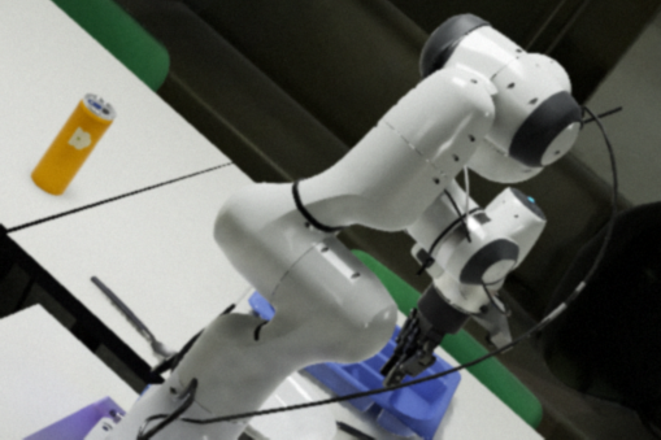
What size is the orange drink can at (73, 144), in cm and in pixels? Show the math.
True size ≈ 16.3 cm
Opposite edges: (42, 190), (104, 100)
Size in pixels = √((104 - 42)² + (190 - 100)²) = 109 px
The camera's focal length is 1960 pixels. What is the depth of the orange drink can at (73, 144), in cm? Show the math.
Distance from the camera = focal length × true size / size in pixels = 1960 × 16.3 / 109 = 293.1 cm
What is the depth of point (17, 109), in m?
3.082
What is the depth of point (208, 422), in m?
2.238
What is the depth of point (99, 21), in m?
3.648
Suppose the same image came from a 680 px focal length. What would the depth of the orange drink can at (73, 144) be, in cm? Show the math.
Distance from the camera = focal length × true size / size in pixels = 680 × 16.3 / 109 = 101.7 cm
